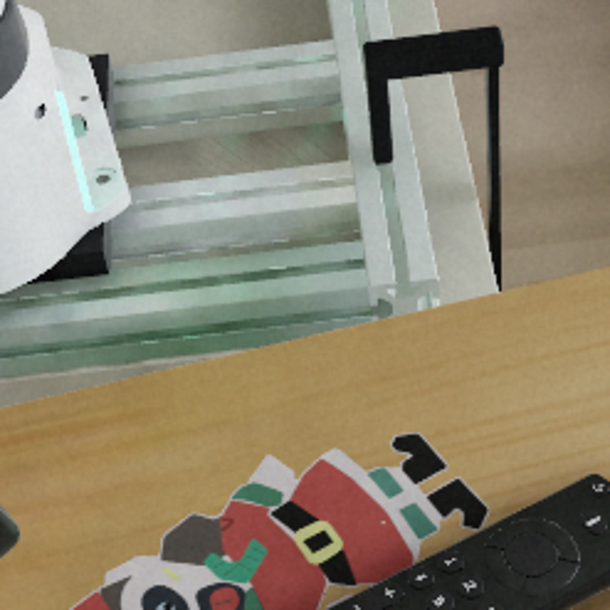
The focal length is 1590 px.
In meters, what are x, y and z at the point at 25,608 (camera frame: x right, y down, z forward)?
(-0.092, 0.100, 0.523)

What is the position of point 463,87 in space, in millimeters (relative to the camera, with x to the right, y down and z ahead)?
(223, -307, 2261)

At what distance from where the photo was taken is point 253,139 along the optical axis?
102.4 cm

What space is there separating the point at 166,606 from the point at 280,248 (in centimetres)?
43.9

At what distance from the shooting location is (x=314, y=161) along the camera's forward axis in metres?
1.003

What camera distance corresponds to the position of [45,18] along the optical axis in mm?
1145

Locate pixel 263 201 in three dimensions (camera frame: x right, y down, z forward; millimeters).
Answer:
(-24, -60, 923)

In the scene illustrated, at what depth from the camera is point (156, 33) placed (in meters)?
1.118

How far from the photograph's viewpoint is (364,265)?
0.889 m

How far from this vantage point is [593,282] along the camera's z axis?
1.983 ft

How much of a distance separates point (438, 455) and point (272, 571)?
0.073m

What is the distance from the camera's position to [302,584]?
0.519 metres

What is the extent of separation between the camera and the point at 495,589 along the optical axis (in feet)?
1.617

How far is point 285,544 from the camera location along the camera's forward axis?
1.743 feet
